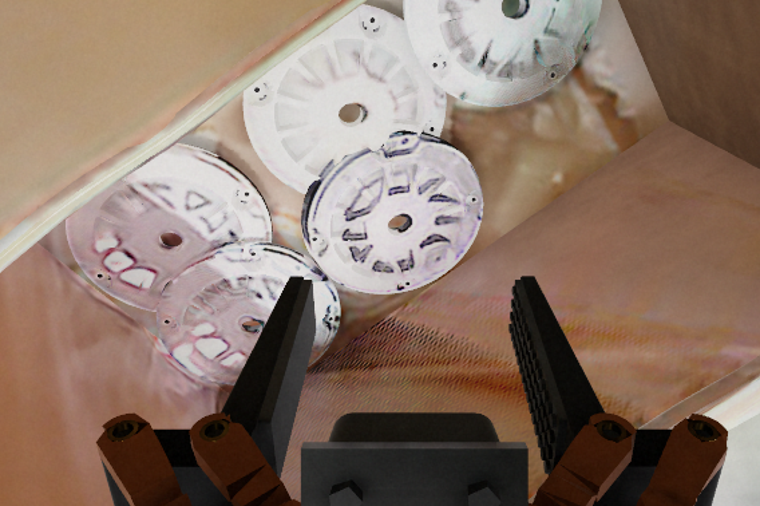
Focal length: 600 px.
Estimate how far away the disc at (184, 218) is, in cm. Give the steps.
Physical size: about 14.1 cm
Endpoints: (91, 279), (248, 177)
Size in the image = sqrt((248 - 91)^2 + (279 - 177)^2) = 187 px
Depth = focal length * physical size / size in the image = 600 * 14.1 / 187 = 45.2 cm
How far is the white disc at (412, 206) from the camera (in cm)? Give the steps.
Physical size: about 13.9 cm
Endpoints: (309, 252), (478, 178)
Size in the image = sqrt((478 - 309)^2 + (252 - 178)^2) = 184 px
Depth = focal length * physical size / size in the image = 600 * 13.9 / 184 = 45.3 cm
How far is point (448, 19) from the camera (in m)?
0.385
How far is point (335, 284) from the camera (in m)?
0.484
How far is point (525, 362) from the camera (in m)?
0.171
